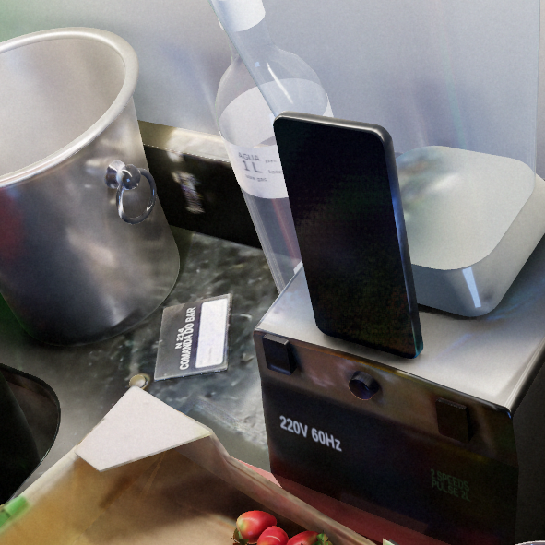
### Answer this for the image: the metal ice bucket at pixel 91,202 closer to the camera than the black phone at pixel 362,224?
nope

### Tell me the distance between the camera and the dark grey card at pixel 195,336. Roughly is fine. Don't use digits.
one hundred centimetres

### Which is nearest the camera out of the spot at pixel 169,128 and the spot at pixel 443,511?
the spot at pixel 443,511

### Estimate how far from the lens the spot at pixel 112,227 is. Roughly is fine. Don't use digits.
ninety-seven centimetres

### which of the spot at pixel 288,419 and the spot at pixel 319,183 does the camera see from farther away
the spot at pixel 288,419

### If you measured from the camera, would the spot at pixel 373,244 or the spot at pixel 0,392 be closer?
the spot at pixel 373,244

### Could you tell me how far apart the dark grey card at pixel 195,336 and the spot at pixel 373,244 really are? Roughly is fine. Don't use digits.
thirty-eight centimetres

